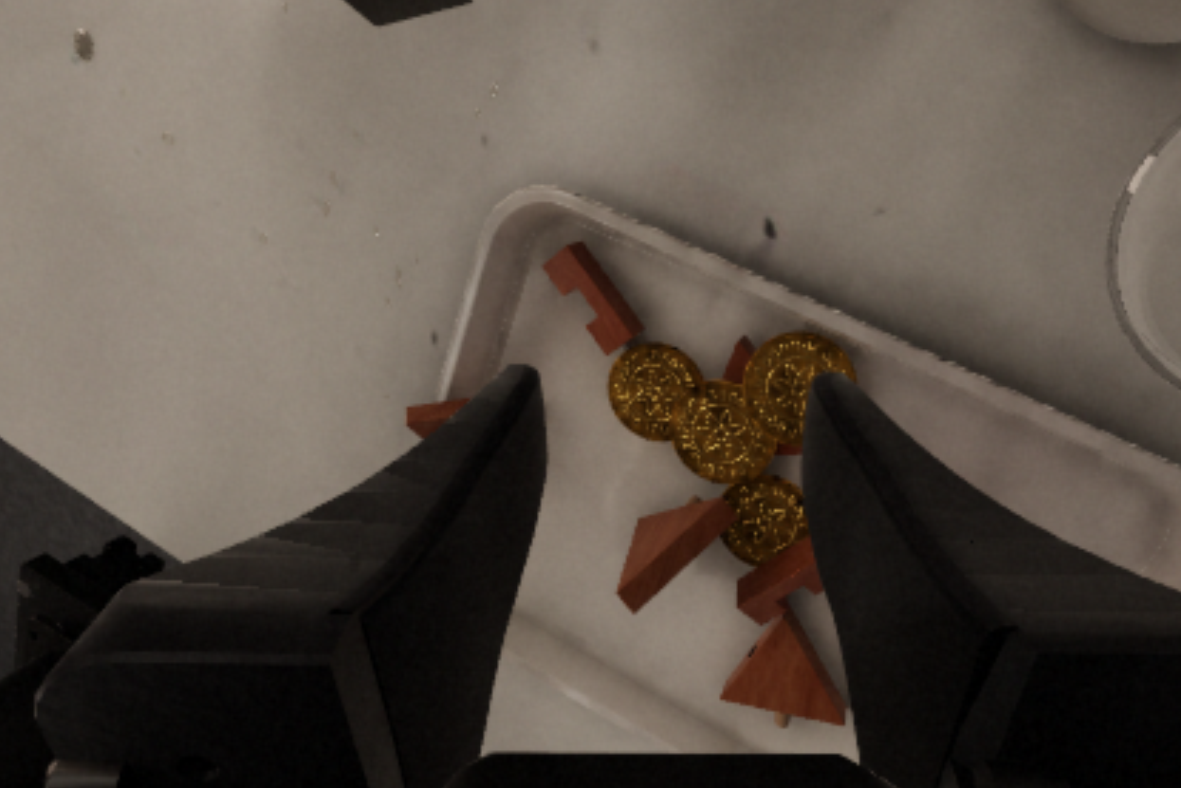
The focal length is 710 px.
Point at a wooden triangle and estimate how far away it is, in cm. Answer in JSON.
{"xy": [670, 547], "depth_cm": 21.8}
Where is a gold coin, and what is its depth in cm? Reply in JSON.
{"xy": [718, 456], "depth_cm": 22.8}
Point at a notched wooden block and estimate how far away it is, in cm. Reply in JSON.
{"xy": [766, 593], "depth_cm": 23.0}
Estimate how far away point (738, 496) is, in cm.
23.9
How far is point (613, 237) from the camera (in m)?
0.232
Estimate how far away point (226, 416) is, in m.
0.308
